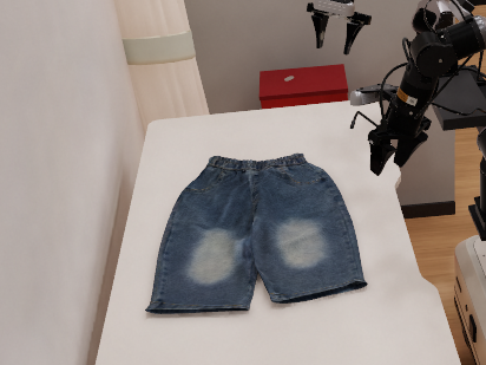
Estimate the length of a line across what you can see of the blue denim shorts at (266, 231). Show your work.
Real size: about 39.0 cm
Edges: (162, 236), (353, 227)
Size in pixels = sqrt((353 - 162)^2 + (236 - 227)^2) = 191 px
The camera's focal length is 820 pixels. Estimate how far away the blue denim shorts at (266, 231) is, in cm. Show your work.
Distance from the camera = focal length * real size / size in pixels = 820 * 39.0 / 191 = 167.4 cm
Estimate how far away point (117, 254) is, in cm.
191.2
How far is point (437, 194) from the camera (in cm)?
297.4
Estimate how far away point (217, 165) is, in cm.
186.8
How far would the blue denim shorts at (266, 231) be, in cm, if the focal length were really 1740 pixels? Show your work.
Distance from the camera = focal length * real size / size in pixels = 1740 * 39.0 / 191 = 355.3 cm
